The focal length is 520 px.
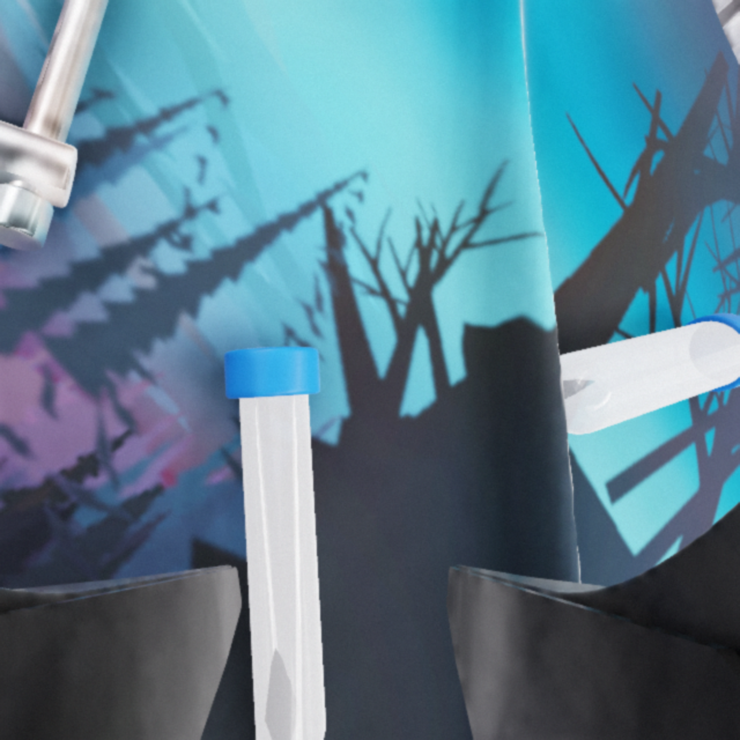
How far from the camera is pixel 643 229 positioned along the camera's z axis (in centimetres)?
22.7

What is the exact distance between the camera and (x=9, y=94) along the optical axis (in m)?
0.113

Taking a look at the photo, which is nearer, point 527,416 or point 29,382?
point 29,382

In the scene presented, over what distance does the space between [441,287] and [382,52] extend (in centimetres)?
7.6

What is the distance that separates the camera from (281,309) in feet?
0.459

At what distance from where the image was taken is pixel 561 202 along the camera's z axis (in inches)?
7.92

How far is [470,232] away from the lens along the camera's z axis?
0.570 feet

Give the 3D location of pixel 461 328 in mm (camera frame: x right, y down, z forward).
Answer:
(30, -13, 170)

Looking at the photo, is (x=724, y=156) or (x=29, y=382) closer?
(x=29, y=382)

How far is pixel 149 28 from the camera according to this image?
0.129 m

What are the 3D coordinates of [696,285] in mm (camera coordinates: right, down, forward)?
(153, -40, 245)

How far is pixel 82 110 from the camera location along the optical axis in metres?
0.120

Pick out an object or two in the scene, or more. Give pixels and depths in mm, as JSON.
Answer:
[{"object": "large clear plastic tube", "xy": [604, 379], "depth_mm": 164}]

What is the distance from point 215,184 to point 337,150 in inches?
1.54

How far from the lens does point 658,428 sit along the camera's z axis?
220 millimetres

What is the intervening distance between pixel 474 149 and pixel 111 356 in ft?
0.429

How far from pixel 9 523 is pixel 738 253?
12.61 inches

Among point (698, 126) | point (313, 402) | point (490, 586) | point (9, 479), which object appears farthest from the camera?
point (698, 126)
